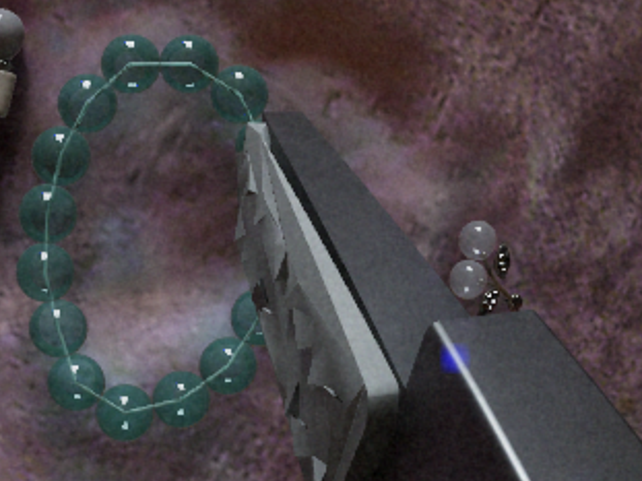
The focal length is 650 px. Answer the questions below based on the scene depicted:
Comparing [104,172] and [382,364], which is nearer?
[382,364]

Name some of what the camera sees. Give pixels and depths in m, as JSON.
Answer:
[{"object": "teal bead bracelet", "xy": [38, 215], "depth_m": 0.107}, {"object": "white bead earring", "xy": [477, 246], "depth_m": 0.132}]

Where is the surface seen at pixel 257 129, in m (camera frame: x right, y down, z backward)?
(-0.006, -0.011, -0.065)

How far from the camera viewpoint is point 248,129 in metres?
0.07

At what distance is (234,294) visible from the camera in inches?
5.05

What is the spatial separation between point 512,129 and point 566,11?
30 mm

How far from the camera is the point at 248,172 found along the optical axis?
0.213 ft

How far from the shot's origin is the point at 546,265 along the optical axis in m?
0.15

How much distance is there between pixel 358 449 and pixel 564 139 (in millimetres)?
123

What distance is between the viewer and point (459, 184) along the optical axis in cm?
13.8

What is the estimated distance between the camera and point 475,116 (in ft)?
0.45

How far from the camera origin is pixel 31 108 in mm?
113

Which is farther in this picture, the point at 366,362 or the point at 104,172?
the point at 104,172

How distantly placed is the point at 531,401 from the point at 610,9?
0.440 ft

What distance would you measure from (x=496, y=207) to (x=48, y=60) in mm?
99

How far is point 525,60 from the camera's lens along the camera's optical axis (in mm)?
138

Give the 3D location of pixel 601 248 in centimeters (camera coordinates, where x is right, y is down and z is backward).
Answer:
(6.8, 0.3, -14.8)
